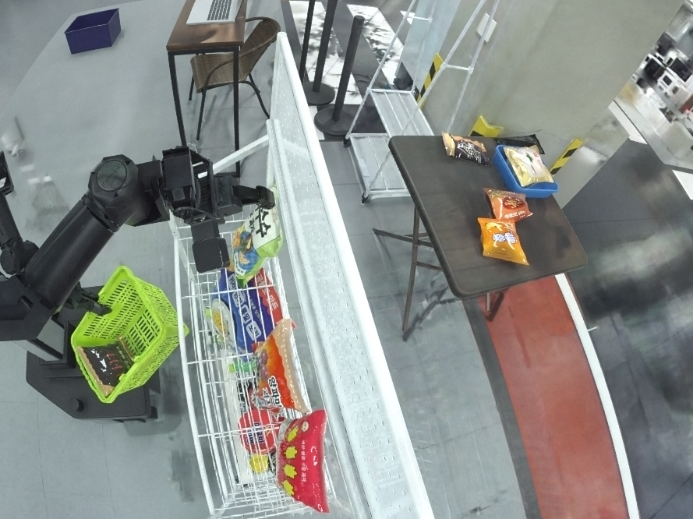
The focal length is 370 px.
Question: Which one is less deep in the scene, the spot at pixel [551, 396] or the green basket near [142, 361]?
a: the green basket near [142, 361]
b: the spot at pixel [551, 396]
Answer: a

Question: How much farther into the scene does the white metal rack near [402, 111] lie than the orange-brown snack bag near [502, 210]?
a: 1.2 metres
b: 0.4 metres
c: 0.7 metres
d: 0.2 metres
Answer: c

Question: Which is closer: the spot at pixel [381, 277], the spot at pixel [108, 178]?
a: the spot at pixel [381, 277]
b: the spot at pixel [108, 178]
Answer: b

Question: The spot at pixel [399, 374] closer than the spot at pixel [263, 125]?
a: No
b: Yes
Answer: b

Question: the depth at the spot at pixel [250, 298]?
a: 0.4 metres
b: 0.3 metres
c: 0.6 metres
d: 0.9 metres
Answer: d

Question: How long would a straight line from the green basket near [142, 361] to the spot at pixel [568, 75] be?
a: 3.9 metres
b: 2.0 metres
Answer: b

